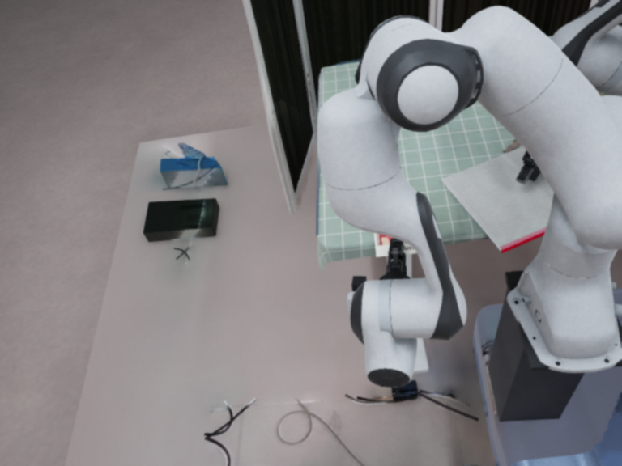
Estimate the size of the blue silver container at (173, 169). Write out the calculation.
Real size ≈ 27.9 cm
Opposite edges: (161, 173), (222, 171)
Size in pixels = √((222 − 161)² + (173 − 171)²) = 61 px
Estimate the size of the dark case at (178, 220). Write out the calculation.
Real size ≈ 30.5 cm
Opposite edges: (145, 222), (218, 218)
Size in pixels = √((218 − 145)² + (222 − 218)²) = 73 px
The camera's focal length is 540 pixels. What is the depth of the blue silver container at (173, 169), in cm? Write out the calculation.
Distance = focal length × real size / size in pixels = 540 × 27.9 / 61 = 247.0 cm
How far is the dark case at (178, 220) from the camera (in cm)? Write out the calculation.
Distance = focal length × real size / size in pixels = 540 × 30.5 / 73 = 225.6 cm
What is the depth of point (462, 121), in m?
1.378
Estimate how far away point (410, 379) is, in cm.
88.3
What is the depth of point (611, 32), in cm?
104.9
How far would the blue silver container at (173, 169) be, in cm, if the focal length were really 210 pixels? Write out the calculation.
Distance = focal length × real size / size in pixels = 210 × 27.9 / 61 = 96.0 cm
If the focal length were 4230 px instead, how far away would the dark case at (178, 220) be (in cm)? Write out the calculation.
Distance = focal length × real size / size in pixels = 4230 × 30.5 / 73 = 1767.3 cm
